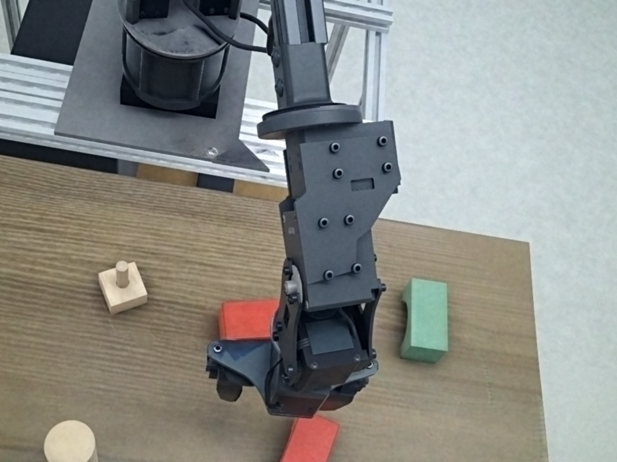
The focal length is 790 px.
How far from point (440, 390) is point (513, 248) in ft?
0.518

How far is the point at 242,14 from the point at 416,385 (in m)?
0.342

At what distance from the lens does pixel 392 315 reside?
2.161 ft

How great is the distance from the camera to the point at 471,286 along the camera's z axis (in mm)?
687

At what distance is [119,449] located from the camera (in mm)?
563

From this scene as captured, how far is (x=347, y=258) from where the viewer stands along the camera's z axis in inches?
14.19

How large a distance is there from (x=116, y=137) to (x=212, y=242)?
0.430 ft

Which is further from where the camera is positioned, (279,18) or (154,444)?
(154,444)

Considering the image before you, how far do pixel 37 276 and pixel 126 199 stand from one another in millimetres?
98

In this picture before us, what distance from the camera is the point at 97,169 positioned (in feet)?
3.377

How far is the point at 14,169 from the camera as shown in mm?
654

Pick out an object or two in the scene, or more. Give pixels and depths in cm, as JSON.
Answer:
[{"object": "green arch", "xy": [431, 301], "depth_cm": 63.7}]

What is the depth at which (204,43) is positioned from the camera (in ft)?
2.070

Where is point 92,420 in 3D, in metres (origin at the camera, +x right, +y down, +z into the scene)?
(-0.156, 0.137, 0.569)

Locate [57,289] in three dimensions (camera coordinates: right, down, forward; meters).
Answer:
(-0.195, 0.046, 0.611)

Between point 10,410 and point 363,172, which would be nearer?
point 363,172

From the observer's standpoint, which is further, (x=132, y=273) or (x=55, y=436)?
(x=132, y=273)

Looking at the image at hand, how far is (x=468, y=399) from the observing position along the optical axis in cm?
63.6
